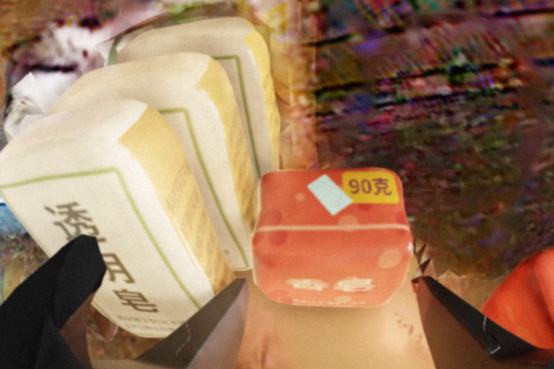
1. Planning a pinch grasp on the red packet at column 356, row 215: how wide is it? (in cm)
6.2
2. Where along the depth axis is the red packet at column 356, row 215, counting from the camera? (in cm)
12.2
